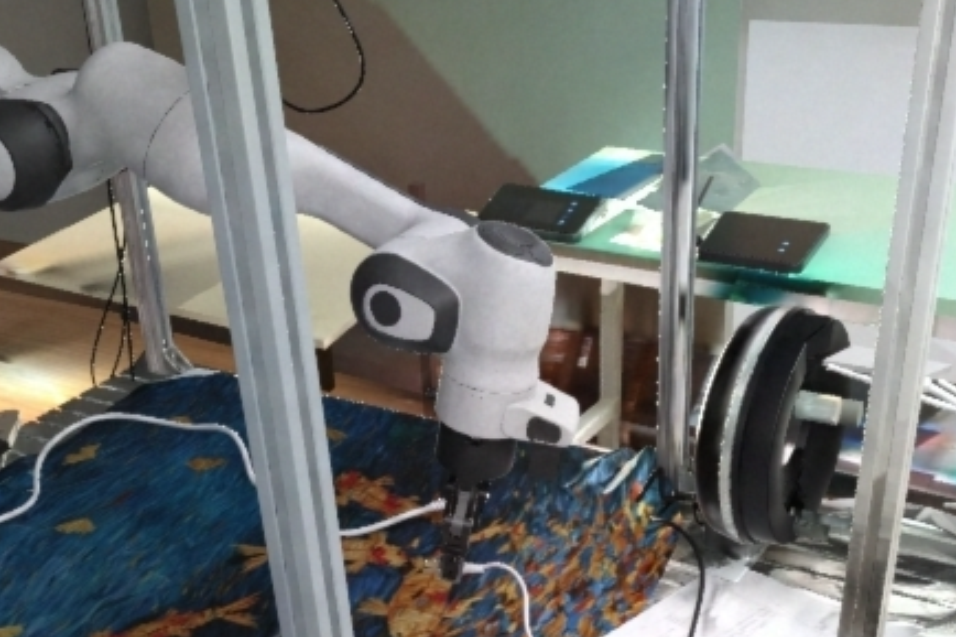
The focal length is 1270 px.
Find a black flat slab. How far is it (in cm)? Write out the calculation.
Location: (791, 254)
Edge pixels: (705, 235), (818, 250)
Span in pixels = sqrt((818 - 705)^2 + (250 - 235)^2) = 114 px
Physical span ≈ 19.3 cm
Distance = focal length * physical span / span in pixels = 1270 * 19.3 / 114 = 215.0 cm
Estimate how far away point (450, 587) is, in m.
1.317
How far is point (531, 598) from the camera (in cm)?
129.1
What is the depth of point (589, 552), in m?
1.362
